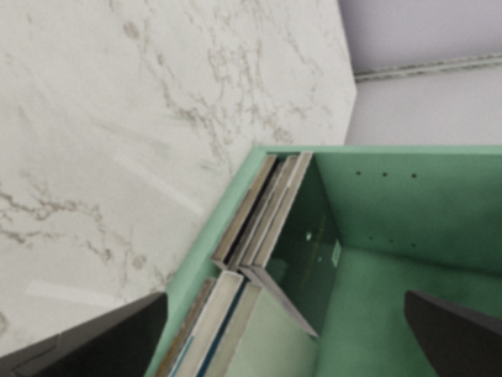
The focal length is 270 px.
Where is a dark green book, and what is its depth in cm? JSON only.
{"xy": [316, 246], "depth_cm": 34.7}
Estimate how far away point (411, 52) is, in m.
0.774
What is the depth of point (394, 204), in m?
0.345
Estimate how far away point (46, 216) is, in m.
0.179
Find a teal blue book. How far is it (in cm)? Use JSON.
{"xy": [183, 375], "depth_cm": 20.4}
